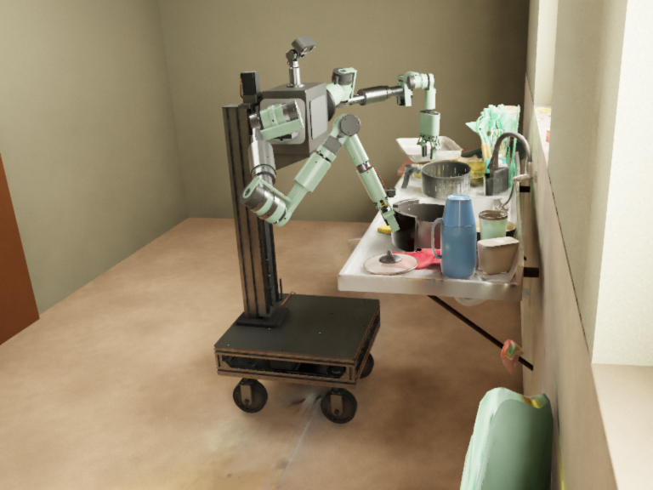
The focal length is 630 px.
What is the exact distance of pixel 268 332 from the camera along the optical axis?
259.2 cm

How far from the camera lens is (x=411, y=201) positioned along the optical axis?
224.5 cm

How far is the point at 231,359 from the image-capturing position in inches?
103.58

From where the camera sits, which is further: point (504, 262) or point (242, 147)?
point (242, 147)

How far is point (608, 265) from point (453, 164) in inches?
82.58

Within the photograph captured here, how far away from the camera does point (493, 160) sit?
98.17 inches

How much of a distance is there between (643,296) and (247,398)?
2.074 m

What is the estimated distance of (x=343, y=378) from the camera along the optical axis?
2.401m

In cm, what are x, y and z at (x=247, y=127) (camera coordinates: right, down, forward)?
(-29.7, -44.4, 235.9)

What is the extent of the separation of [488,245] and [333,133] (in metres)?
0.574

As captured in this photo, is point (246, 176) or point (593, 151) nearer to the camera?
point (593, 151)

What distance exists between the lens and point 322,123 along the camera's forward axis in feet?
7.849

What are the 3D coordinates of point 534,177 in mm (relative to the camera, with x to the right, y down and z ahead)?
(770, -250, 2315)

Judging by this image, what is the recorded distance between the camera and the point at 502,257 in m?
1.863

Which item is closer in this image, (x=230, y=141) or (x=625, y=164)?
(x=625, y=164)

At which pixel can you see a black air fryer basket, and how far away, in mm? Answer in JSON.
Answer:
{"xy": [433, 173], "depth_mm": 2836}

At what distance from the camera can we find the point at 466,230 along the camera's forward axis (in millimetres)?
1807

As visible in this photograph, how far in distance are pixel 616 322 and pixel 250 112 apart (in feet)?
5.892

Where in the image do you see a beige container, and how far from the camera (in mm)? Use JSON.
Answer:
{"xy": [502, 251], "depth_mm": 1857}

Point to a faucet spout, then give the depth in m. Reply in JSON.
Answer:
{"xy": [493, 160], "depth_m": 2.494}

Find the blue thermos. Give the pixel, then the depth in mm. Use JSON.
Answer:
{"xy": [457, 255], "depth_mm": 1828}
